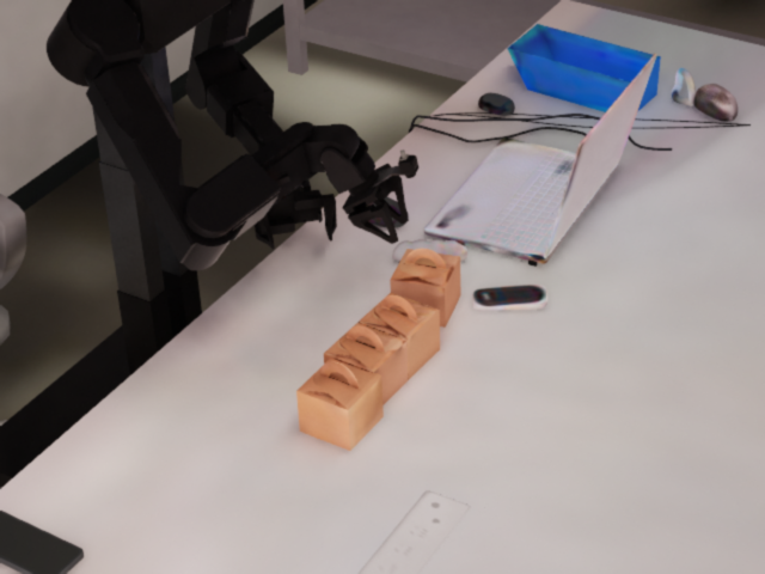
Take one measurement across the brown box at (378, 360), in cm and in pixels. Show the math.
Actual span ≈ 13.0 cm
Edges: (343, 335), (407, 381)
Span in pixels = sqrt((407 - 343)^2 + (381 - 335)^2) = 79 px
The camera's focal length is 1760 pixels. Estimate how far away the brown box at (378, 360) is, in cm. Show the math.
Distance from the camera = focal length * actual span / span in pixels = 1760 * 13.0 / 79 = 289.6 cm
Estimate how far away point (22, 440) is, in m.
3.548
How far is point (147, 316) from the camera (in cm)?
334.2
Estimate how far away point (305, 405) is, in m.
2.723
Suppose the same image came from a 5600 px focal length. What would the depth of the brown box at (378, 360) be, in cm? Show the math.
Distance from the camera = focal length * actual span / span in pixels = 5600 * 13.0 / 79 = 921.5 cm
